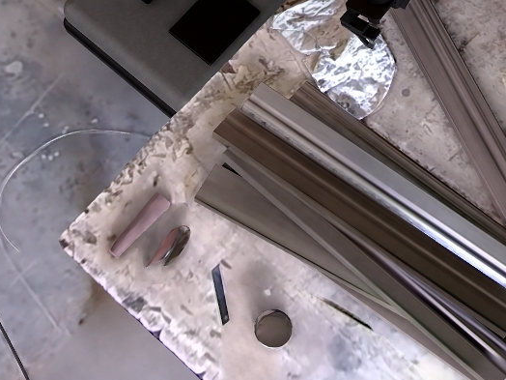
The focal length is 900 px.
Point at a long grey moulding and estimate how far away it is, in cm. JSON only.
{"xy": [475, 253], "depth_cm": 150.0}
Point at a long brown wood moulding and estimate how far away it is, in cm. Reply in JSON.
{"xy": [448, 71], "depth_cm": 160.5}
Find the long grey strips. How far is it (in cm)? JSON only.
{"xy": [455, 330], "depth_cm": 145.1}
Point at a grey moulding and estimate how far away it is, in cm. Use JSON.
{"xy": [257, 212], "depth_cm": 153.9}
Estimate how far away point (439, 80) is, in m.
1.60
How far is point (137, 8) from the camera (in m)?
2.39
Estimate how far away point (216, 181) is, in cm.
155.8
